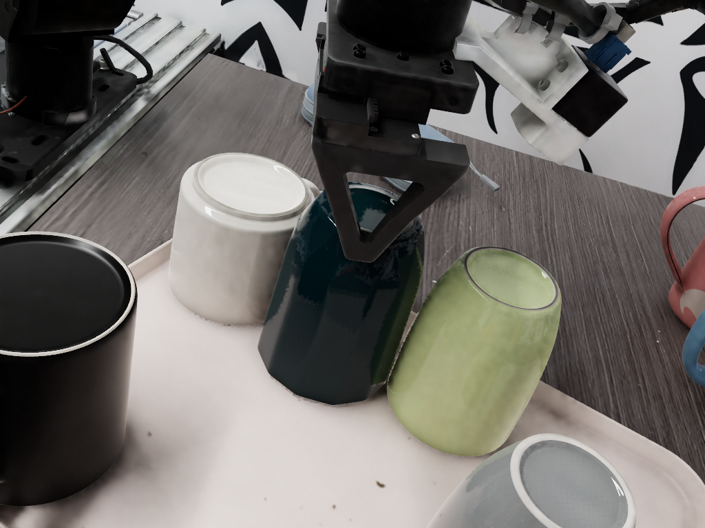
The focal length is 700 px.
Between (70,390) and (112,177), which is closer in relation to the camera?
(70,390)

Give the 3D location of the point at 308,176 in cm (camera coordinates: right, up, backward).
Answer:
(-4.0, 7.9, -62.7)

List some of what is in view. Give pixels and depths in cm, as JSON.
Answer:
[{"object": "light green mug", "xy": [498, 350], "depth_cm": 36.2}]

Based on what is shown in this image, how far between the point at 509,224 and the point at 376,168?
38.1 cm

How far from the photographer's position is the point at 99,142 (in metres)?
0.581

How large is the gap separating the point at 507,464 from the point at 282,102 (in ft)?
1.761

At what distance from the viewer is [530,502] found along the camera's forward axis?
0.855 ft

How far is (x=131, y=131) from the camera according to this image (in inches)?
23.83

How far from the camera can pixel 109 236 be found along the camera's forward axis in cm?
48.9

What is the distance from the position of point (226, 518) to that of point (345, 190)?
0.169m

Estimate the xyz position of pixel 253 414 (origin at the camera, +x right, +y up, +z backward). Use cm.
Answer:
(-5.5, -8.5, -39.3)

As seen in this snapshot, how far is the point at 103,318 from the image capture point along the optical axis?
0.953 ft

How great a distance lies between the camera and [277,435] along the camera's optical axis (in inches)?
15.18

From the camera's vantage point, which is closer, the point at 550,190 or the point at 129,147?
the point at 129,147

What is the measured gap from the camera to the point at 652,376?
1.719 feet

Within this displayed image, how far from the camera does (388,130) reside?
29.1cm

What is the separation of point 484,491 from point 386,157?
5.53 inches

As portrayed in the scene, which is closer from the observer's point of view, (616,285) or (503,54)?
(503,54)
